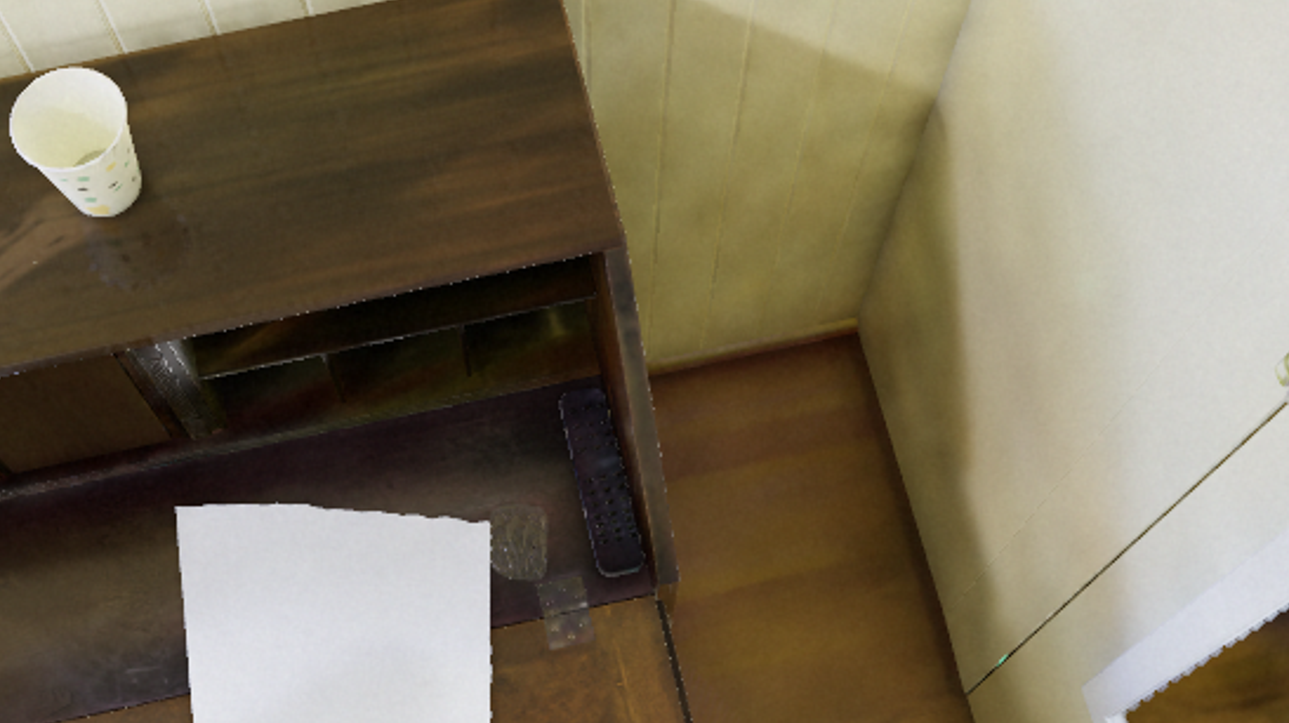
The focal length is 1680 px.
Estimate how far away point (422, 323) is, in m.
1.475
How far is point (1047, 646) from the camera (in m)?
1.885
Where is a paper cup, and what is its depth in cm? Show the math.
Pixel: (83, 111)
Edge pixels: (29, 84), (141, 186)
Span in the image = √((141 − 29)² + (186 − 84)²) = 151 px
True span ≈ 12.1 cm
Depth = focal length × true span / span in the image = 1680 × 12.1 / 151 = 134.6 cm
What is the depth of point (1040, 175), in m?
1.615
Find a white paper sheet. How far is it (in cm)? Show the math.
Pixel: (286, 693)
Edge pixels: (188, 672), (490, 651)
Span in the image = √((490 − 188)² + (672 − 651)²) = 303 px
True span ≈ 27.3 cm
Depth = focal length × true span / span in the image = 1680 × 27.3 / 303 = 151.4 cm
